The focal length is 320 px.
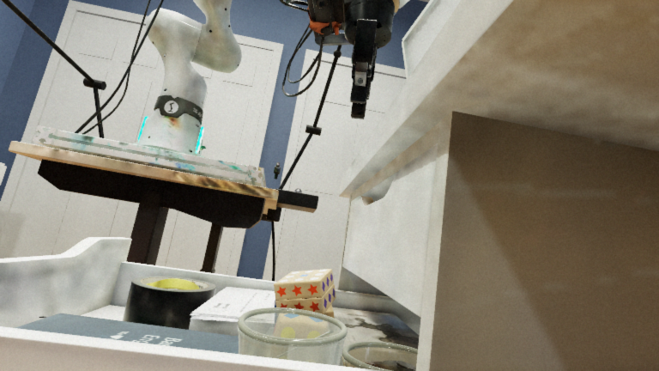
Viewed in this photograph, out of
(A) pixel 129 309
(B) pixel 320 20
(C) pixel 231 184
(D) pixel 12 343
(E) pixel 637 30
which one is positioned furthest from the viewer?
(C) pixel 231 184

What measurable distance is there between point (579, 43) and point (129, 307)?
0.45 metres

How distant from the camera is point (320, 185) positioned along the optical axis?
2.40 m

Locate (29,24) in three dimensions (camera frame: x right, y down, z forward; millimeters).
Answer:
(-820, -440, 874)

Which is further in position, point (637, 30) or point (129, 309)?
point (129, 309)

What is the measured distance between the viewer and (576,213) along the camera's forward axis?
7.01 inches

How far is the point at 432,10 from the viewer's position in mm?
1281

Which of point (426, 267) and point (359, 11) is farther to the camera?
point (359, 11)

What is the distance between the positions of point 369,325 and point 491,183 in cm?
27.3

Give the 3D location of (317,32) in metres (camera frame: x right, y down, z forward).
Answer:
(-0.021, -0.261, 0.545)

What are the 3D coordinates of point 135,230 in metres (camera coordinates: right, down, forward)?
(-0.471, 0.109, 0.775)

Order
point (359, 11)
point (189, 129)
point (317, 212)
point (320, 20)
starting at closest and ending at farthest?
point (359, 11)
point (320, 20)
point (189, 129)
point (317, 212)

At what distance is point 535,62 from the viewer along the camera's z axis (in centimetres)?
13.0

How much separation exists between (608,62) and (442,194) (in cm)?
8.7

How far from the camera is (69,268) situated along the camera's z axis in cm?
35.1

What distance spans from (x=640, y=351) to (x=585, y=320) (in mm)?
33

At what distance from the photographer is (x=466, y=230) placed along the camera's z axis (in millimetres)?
171

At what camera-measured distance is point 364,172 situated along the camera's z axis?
1.213ft

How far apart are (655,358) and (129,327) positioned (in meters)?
0.38

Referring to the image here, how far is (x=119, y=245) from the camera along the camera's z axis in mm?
442

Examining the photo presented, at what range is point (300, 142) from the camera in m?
2.44

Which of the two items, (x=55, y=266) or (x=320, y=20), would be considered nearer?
(x=55, y=266)

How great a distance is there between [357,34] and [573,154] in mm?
323
